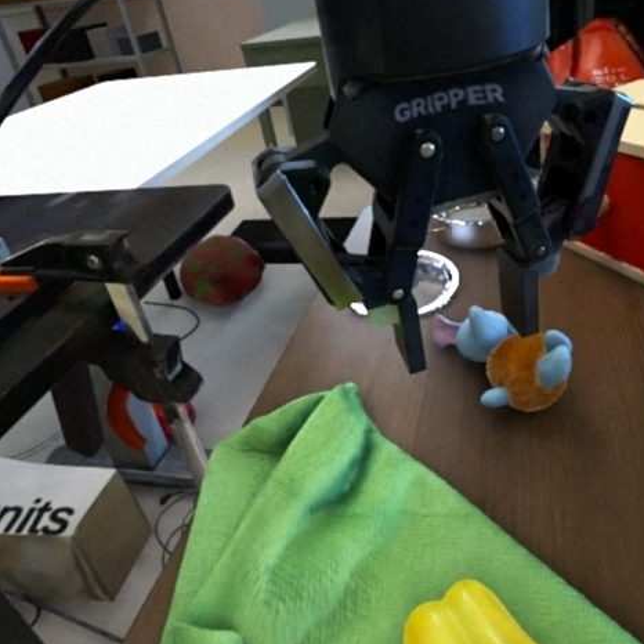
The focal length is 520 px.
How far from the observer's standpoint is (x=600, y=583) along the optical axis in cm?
23.2

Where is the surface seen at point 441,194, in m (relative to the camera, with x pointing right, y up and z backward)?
(0.044, 0.048, -0.174)

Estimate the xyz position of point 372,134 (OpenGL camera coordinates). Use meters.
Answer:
(0.017, 0.063, -0.158)

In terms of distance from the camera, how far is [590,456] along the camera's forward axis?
0.899 ft

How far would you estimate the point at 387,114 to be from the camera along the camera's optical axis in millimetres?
154

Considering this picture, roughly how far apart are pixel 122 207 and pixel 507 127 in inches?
15.84

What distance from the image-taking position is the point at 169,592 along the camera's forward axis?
28.2 centimetres

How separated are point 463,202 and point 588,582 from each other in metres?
0.171

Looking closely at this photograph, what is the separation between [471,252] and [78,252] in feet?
0.993

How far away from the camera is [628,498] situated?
0.832 ft

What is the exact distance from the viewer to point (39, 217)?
1.634 ft

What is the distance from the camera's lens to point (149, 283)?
38.4 centimetres

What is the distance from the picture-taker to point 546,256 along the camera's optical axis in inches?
7.65

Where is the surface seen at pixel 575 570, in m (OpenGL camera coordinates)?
(0.113, -0.100, -0.239)

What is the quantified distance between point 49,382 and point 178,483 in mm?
930

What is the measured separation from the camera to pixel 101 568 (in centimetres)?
105.5
